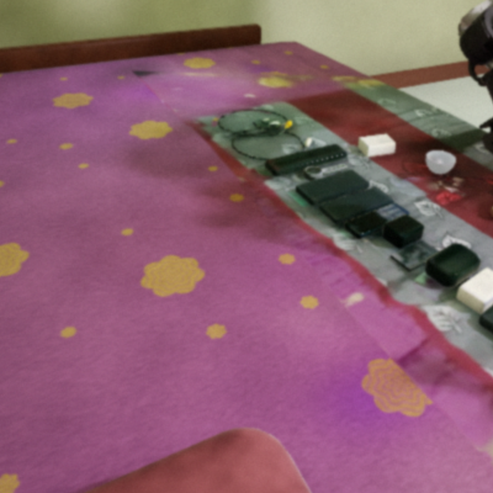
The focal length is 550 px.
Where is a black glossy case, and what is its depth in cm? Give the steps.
Location: (459, 255)
Opposite edges: (442, 249), (463, 280)
Apparent size = √((463 − 442)² + (280 − 249)²) = 37 px
Actual size ≈ 5.8 cm
Depth = focal length × actual size ÷ apparent size = 550 × 5.8 ÷ 37 = 86.2 cm
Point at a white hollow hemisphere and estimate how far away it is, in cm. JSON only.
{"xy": [435, 160], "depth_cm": 113.6}
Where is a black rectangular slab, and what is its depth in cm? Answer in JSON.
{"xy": [334, 185], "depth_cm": 103.0}
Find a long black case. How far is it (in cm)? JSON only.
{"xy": [335, 153], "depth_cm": 112.7}
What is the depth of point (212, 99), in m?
1.37
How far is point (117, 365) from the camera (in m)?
0.67
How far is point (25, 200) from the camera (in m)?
0.96
